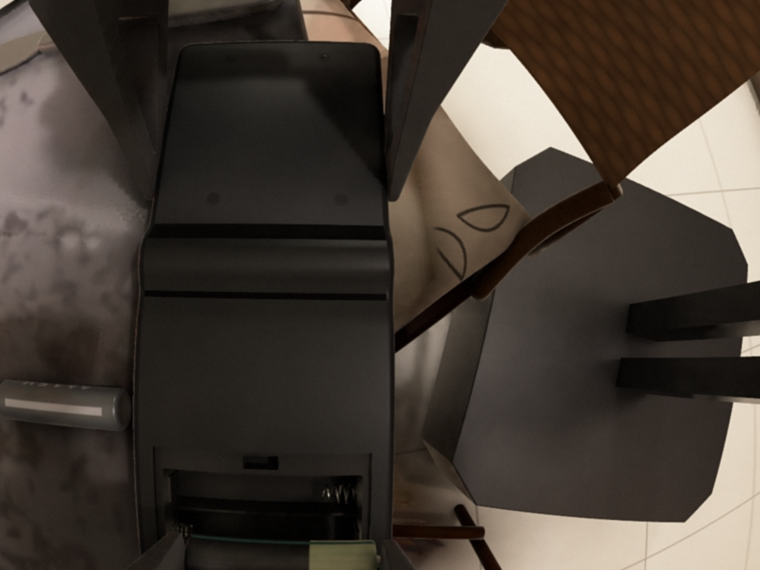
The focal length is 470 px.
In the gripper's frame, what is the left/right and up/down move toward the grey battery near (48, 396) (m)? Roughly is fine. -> 0.08m to the left, 0.02m up.
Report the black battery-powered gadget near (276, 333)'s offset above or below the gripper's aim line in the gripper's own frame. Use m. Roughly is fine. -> 0.04m up.
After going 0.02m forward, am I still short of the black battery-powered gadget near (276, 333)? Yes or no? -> Yes.
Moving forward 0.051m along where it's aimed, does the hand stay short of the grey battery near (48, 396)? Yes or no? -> No.
